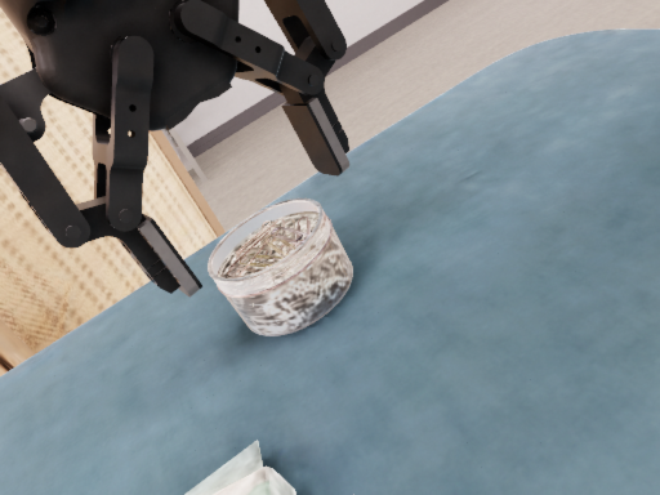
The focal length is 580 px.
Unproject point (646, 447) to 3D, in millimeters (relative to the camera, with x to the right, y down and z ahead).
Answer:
(82, 52, 151)

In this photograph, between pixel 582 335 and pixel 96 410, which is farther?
pixel 96 410

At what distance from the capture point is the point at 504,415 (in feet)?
0.582

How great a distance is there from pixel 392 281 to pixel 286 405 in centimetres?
7.2

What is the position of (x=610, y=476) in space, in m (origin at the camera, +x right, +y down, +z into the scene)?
(0.072, 0.059, 0.149)

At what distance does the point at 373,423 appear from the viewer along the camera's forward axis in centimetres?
19.8

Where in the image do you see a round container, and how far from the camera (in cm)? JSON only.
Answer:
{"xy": [279, 298], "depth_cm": 24.7}

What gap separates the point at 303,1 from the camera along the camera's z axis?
0.238 metres

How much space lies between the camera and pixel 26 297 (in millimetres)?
582

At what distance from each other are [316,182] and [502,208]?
147 millimetres

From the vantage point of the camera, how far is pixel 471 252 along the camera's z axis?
0.249m

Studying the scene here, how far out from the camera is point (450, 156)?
1.067 ft

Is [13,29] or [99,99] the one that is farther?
[13,29]

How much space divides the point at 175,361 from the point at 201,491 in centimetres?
9.9

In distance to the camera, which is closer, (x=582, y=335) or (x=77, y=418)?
(x=582, y=335)

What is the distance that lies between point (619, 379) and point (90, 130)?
29.24 inches

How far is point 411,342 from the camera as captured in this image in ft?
0.725

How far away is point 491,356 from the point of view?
7.80 inches
